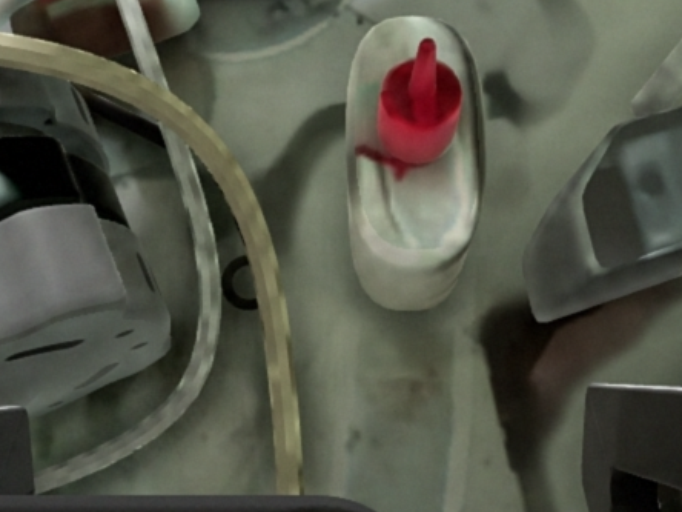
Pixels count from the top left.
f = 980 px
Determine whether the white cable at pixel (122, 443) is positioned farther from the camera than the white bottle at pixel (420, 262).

yes

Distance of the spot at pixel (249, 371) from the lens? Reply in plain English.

Depth: 249 mm.

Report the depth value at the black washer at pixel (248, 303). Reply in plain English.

Somewhere near 250 mm.

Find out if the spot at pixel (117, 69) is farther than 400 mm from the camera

no

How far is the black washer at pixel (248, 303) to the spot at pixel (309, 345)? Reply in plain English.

19 mm

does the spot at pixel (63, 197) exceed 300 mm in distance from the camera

no

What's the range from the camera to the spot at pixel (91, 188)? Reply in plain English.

Approximately 199 mm.

